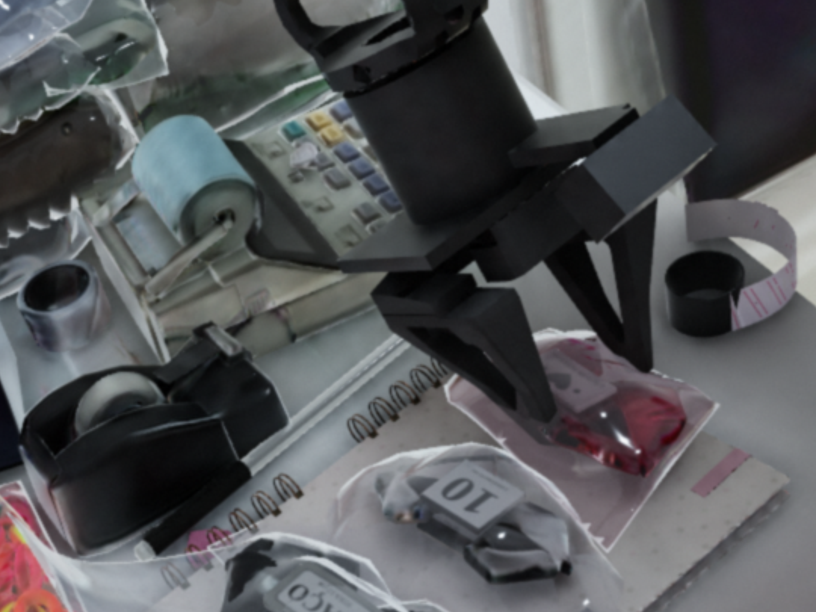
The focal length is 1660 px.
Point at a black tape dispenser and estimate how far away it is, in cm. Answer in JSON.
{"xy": [98, 457], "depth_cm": 66.9}
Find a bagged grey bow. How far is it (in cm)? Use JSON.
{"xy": [410, 541], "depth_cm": 61.1}
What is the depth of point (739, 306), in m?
0.684
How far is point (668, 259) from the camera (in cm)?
73.4
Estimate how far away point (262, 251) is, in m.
0.734
